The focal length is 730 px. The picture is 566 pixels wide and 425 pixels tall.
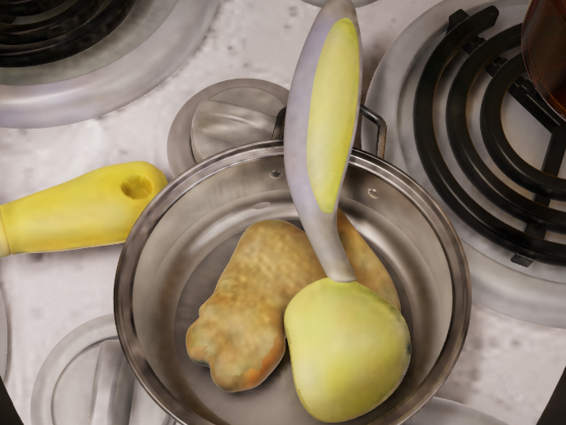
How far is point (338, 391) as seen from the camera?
7.88 inches

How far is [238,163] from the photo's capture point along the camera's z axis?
0.738ft

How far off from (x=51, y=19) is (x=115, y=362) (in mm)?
127

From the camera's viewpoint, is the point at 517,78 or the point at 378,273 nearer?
the point at 378,273

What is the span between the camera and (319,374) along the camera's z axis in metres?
0.200

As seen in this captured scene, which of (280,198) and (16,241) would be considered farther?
(280,198)

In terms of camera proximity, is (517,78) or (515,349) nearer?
(515,349)

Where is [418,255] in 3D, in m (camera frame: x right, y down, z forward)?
(0.042, 0.014, 0.228)

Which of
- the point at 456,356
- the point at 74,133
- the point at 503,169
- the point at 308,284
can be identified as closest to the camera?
the point at 456,356

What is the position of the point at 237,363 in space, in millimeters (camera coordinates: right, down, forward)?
(-12, 41, 199)

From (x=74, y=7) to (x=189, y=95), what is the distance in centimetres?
5.1

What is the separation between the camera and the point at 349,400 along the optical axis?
20.1cm

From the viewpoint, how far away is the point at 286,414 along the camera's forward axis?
0.680 ft

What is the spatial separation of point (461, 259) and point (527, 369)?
0.168 feet

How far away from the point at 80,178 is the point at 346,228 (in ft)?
0.286

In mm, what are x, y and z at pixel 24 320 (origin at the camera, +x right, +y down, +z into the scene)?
(-83, 35, 232)

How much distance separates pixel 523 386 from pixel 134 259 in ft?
0.408

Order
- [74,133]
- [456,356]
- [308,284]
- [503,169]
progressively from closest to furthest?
[456,356]
[308,284]
[503,169]
[74,133]

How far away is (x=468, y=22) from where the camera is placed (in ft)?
0.844

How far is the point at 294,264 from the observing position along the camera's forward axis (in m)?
0.215

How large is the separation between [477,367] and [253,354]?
74 mm

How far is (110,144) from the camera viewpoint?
0.259 m

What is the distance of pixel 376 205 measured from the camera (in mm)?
233
